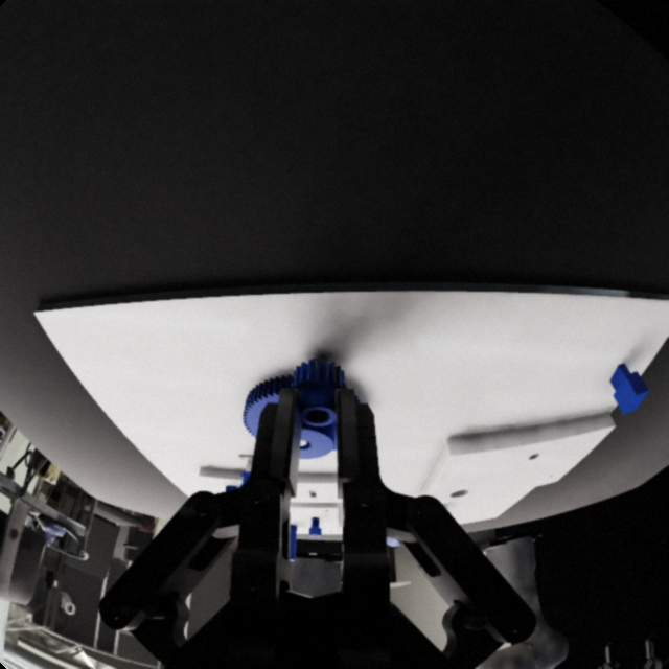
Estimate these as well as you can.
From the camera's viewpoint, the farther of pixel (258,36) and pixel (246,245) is pixel (246,245).
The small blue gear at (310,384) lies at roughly 0.124 meters from the camera.
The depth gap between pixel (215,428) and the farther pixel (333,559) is 0.363 meters.
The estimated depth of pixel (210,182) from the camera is 0.094 meters.
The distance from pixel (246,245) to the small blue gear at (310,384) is 0.058 meters.
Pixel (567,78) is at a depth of 0.062 meters.
